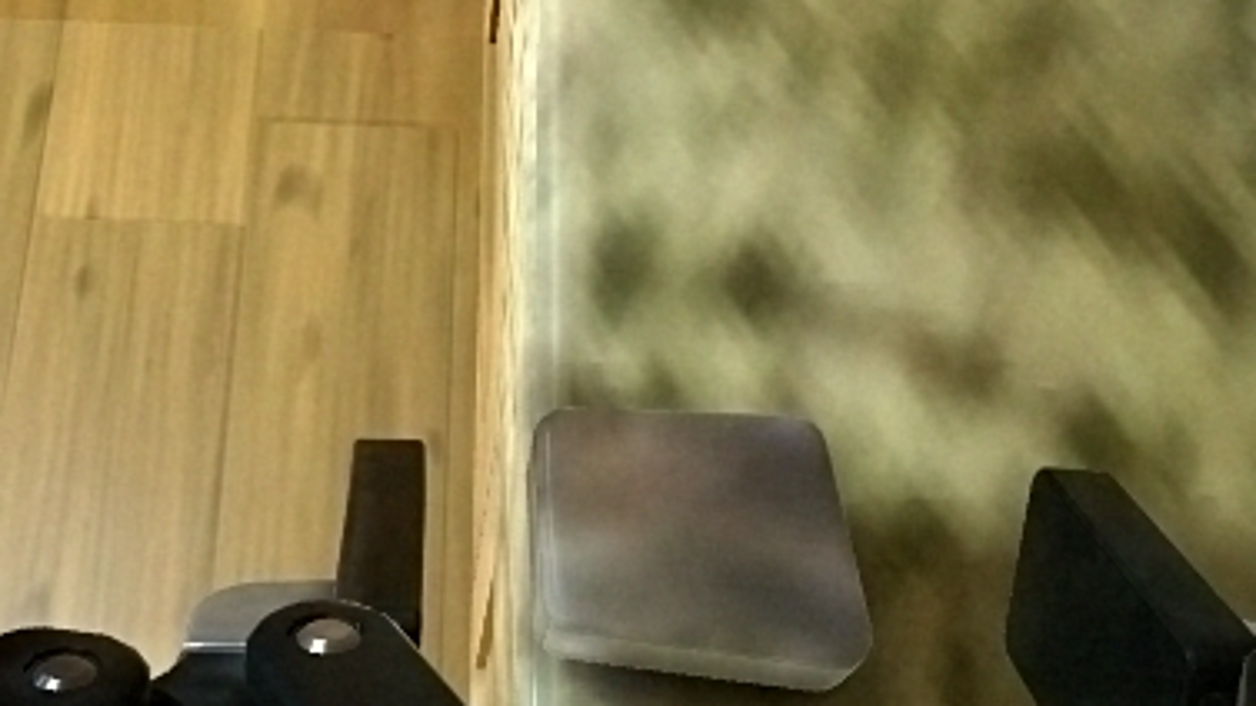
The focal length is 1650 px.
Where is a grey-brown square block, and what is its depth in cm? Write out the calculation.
Position in the image: (634, 547)
Edges: (530, 542), (852, 553)
Size in the image = √((852 - 530)² + (553 - 542)²) = 322 px
Physical size ≈ 3.6 cm
Distance = focal length · physical size / size in the image = 1650 · 3.6 / 322 = 18.4 cm
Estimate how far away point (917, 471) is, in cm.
20.6
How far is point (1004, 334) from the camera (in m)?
0.214
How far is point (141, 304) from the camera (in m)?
1.161
